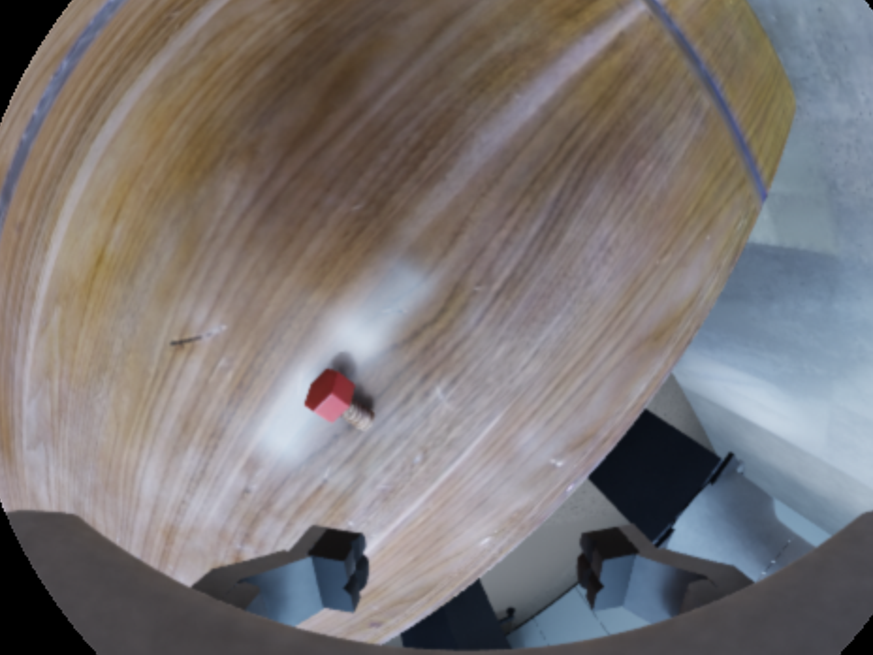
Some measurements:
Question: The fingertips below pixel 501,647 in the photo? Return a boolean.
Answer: false

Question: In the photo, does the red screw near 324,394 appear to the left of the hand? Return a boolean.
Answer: true

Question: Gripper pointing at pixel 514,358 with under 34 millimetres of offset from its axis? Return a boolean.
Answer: false

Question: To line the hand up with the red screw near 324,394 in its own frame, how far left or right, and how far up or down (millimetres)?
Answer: 67 millimetres left, then 35 millimetres up

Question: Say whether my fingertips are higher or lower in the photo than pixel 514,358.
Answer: lower

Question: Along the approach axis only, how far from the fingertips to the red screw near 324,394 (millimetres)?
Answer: ~65 millimetres

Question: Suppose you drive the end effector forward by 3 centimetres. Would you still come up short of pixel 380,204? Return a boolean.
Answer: true

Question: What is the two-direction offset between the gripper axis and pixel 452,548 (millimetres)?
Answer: 13 millimetres left, then 100 millimetres down

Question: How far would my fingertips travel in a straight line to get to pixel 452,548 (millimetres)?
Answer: ~181 millimetres

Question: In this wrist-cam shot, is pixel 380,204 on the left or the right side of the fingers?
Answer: left

